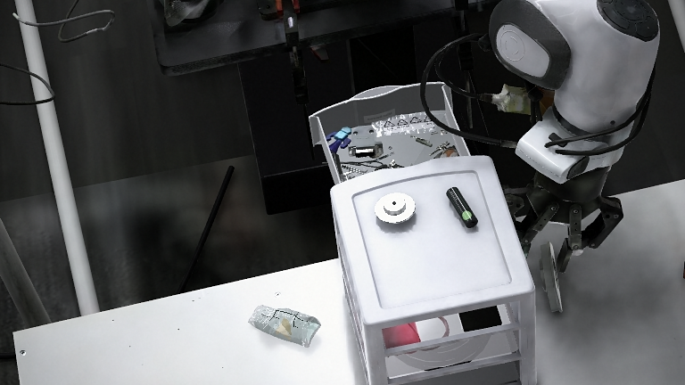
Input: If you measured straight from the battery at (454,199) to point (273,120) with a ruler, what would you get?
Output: 125 cm
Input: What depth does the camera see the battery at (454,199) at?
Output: 197 cm
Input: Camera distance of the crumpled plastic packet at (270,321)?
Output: 209 cm
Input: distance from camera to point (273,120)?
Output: 319 cm
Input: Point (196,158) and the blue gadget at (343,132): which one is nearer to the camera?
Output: the blue gadget at (343,132)
